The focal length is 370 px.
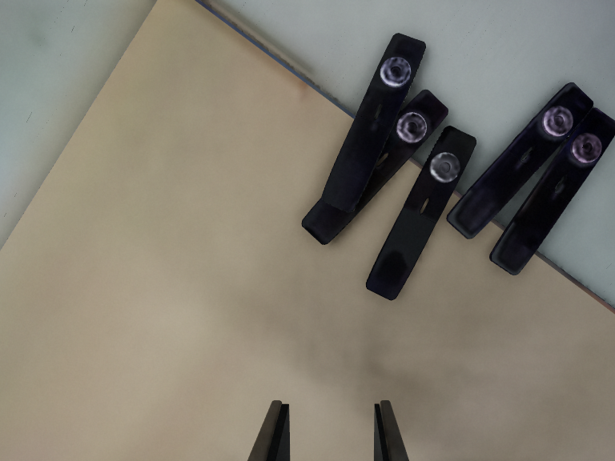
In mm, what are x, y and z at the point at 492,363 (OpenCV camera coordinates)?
(100, 72, 191)

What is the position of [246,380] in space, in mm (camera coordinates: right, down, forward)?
(-33, 83, 209)

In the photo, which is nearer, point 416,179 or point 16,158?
point 416,179

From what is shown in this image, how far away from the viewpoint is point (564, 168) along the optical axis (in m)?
0.176

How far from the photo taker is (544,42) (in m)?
0.177

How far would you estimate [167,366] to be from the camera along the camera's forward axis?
21.4 centimetres

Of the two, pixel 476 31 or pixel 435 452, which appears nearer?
pixel 476 31

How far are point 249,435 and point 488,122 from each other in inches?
8.50

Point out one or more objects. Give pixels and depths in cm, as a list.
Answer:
- black strap (525, 220): 17.9 cm

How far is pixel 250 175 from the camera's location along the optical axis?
196mm

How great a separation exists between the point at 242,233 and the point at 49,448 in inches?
6.74

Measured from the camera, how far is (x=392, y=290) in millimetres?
190

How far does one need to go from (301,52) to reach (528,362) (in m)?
0.204

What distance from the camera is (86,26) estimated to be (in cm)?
20.5

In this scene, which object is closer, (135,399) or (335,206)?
(335,206)

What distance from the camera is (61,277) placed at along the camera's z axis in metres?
0.215

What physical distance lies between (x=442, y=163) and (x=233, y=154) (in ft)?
0.351

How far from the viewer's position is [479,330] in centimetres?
19.0
